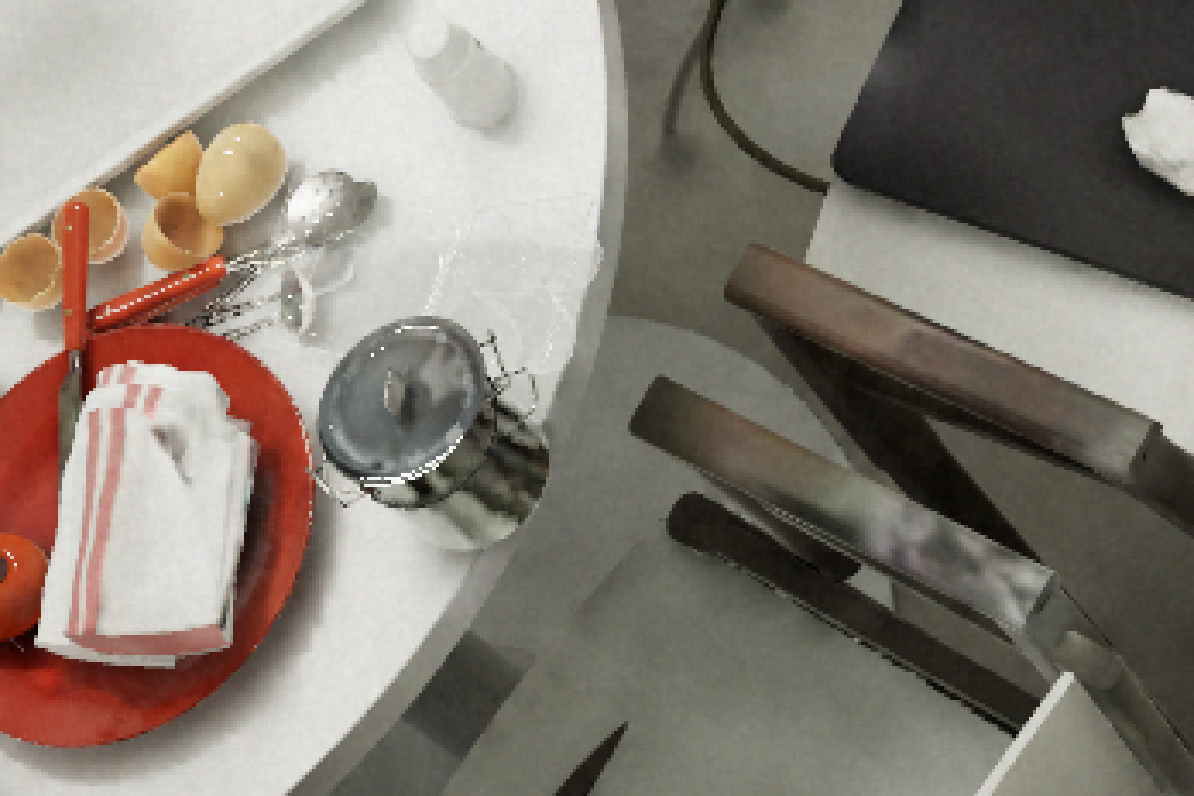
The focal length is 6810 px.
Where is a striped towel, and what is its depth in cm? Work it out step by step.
Pixel: (162, 506)
Edge pixels: (150, 658), (172, 367)
Size in pixels = √((172 - 150)² + (658 - 367)²) = 292 px
Actual size ≈ 16.5 cm
Distance = focal length × actual size / size in pixels = 6810 × 16.5 / 292 = 384.8 cm
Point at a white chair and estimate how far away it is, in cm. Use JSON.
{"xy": [945, 293], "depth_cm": 410.3}
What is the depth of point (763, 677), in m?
4.061
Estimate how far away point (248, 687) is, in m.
3.803
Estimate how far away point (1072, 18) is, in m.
4.117
